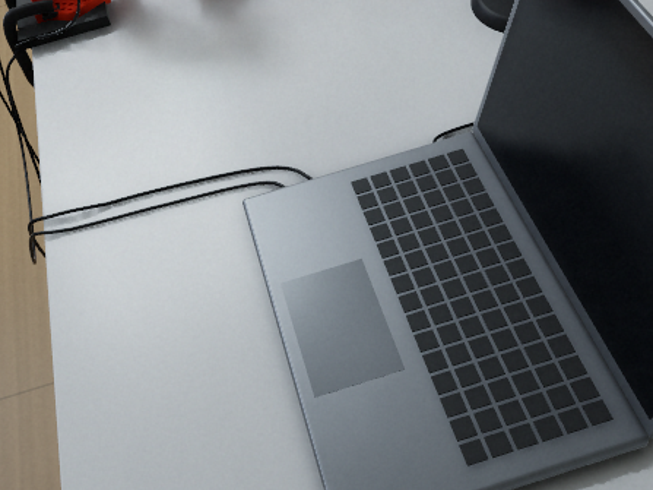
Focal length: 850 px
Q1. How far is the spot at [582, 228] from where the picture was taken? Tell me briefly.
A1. The depth is 24.5 inches.

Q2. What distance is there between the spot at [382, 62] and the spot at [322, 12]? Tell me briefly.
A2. Just about 4.5 inches.

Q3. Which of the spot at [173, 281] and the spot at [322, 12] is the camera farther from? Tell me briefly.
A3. My answer is the spot at [322, 12].

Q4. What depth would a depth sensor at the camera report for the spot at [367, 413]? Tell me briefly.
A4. 24.2 inches or so.

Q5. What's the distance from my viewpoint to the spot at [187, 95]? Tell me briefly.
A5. About 34.6 inches from the camera.

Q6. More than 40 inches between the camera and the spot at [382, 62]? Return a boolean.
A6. false

